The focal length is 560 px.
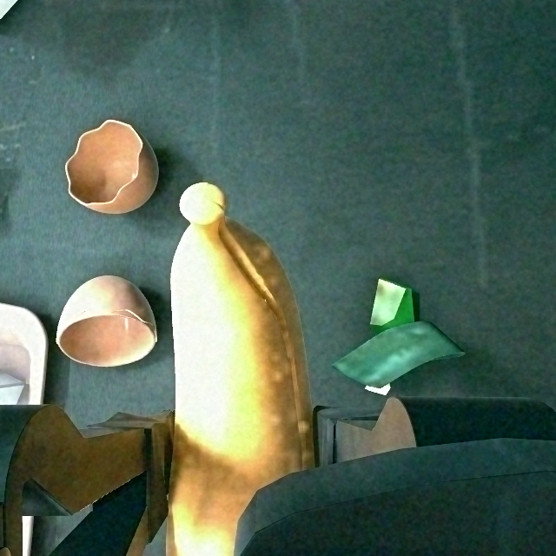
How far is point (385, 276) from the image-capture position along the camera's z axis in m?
0.26

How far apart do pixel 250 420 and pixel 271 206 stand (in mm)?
165

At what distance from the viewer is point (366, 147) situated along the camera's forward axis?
0.863 ft

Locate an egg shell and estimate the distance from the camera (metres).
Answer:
(113, 162), 0.282 metres

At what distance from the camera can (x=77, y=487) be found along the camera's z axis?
84 millimetres

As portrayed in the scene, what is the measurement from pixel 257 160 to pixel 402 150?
6.9 cm

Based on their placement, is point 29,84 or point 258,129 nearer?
point 258,129

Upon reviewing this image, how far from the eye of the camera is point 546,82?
24.9 cm

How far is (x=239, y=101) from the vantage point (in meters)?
0.28

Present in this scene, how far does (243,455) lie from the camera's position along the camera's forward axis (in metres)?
0.12

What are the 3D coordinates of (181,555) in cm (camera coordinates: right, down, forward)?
(-1.9, 5.5, 11.1)

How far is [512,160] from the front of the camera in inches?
9.80

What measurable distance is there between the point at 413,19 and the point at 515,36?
1.82 inches

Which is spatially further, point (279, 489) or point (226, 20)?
point (226, 20)

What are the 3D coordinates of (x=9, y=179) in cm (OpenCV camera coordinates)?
(-14.3, -5.3, 30.2)

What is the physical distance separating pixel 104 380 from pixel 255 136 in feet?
0.46

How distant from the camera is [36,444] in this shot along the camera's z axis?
0.237 ft

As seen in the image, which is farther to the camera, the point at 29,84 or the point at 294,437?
the point at 29,84
